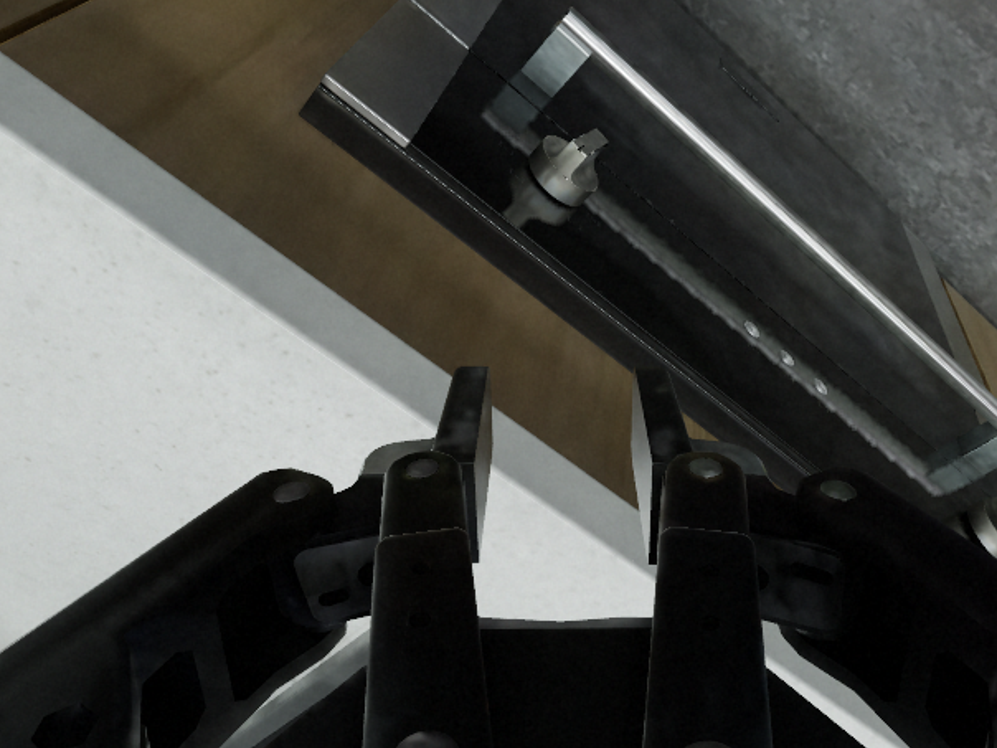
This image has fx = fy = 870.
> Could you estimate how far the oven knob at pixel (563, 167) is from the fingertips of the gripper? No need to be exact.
I'd put it at 0.27 metres.
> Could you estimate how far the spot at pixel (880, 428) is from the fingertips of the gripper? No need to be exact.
I'd put it at 0.43 metres.
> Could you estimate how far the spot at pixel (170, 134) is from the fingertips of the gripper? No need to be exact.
I'd put it at 0.22 metres.
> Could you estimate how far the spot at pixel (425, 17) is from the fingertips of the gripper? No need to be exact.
I'd put it at 0.35 metres.
